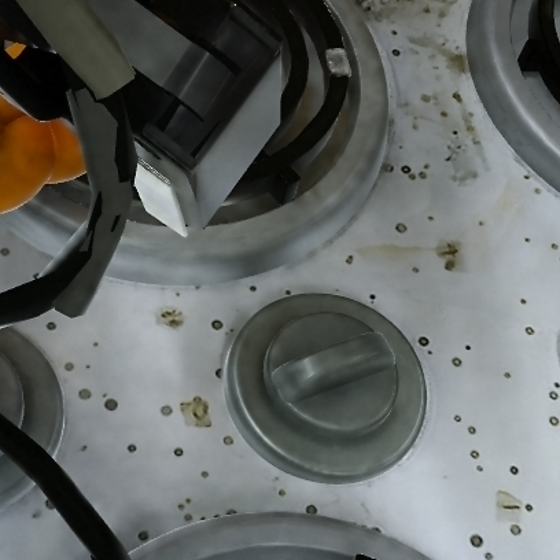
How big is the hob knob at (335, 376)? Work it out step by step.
Physical size ≈ 3.5 cm
Edges: (270, 343), (393, 405)
Apparent size = √((393 - 270)² + (405 - 343)²) = 138 px
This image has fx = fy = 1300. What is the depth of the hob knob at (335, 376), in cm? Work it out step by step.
Depth = focal length × physical size / apparent size = 1300 × 3.5 / 138 = 33.0 cm
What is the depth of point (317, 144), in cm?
36.1
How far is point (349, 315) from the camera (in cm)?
35.0
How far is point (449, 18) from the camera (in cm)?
42.0
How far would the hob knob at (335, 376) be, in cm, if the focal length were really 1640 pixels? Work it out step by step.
Depth = focal length × physical size / apparent size = 1640 × 3.5 / 138 = 41.6 cm
